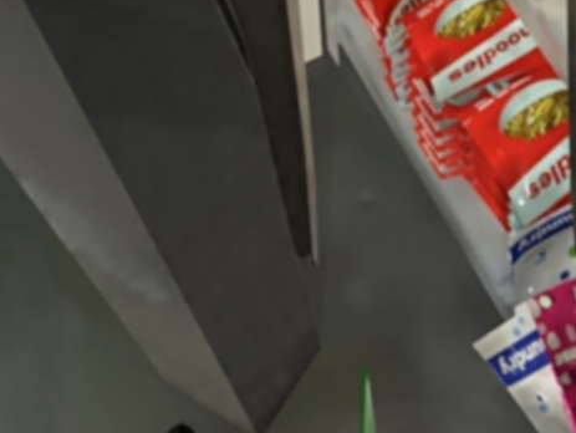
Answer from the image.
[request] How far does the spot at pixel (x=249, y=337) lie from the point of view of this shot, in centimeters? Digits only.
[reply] 98
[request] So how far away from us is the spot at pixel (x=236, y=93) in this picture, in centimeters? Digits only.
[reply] 69
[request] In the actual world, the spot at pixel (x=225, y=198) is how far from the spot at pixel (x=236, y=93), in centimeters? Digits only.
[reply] 10
